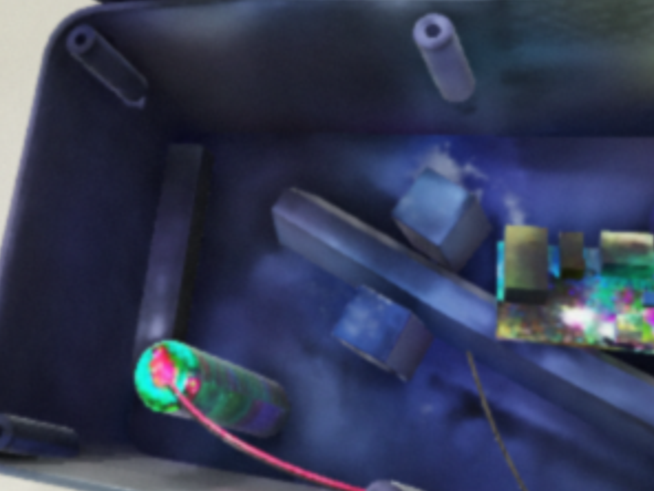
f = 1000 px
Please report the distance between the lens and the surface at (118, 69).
311 mm
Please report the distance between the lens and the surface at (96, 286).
323 mm
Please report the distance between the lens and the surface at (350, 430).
321 mm
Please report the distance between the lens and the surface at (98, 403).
325 mm
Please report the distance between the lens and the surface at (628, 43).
276 mm
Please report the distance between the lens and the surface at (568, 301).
290 mm
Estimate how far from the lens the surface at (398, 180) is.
340 mm
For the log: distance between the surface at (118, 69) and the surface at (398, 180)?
100 mm
